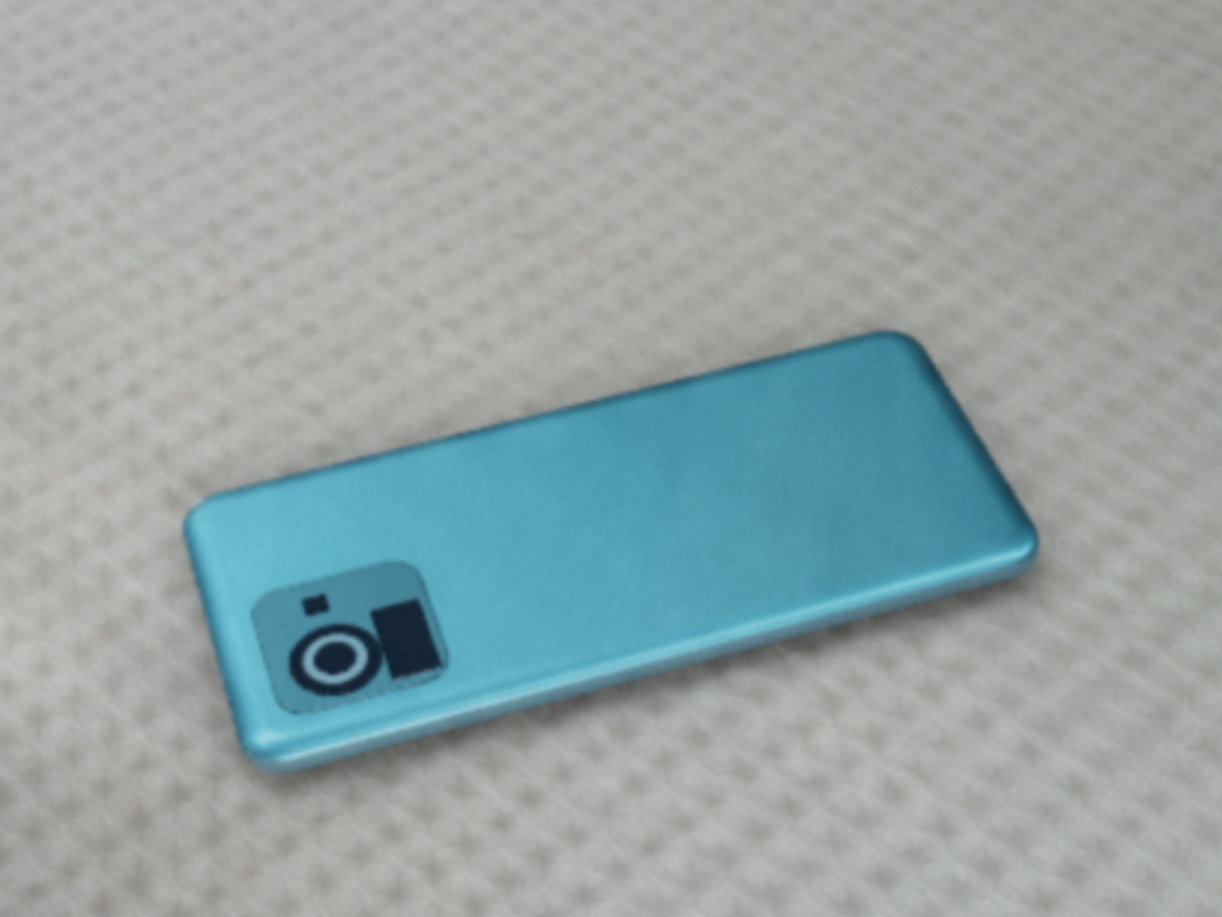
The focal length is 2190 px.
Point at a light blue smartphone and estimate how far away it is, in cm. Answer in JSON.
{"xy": [575, 577], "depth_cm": 43.2}
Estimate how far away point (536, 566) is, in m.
0.43
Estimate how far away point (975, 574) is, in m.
0.43
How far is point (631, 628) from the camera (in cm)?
42.3
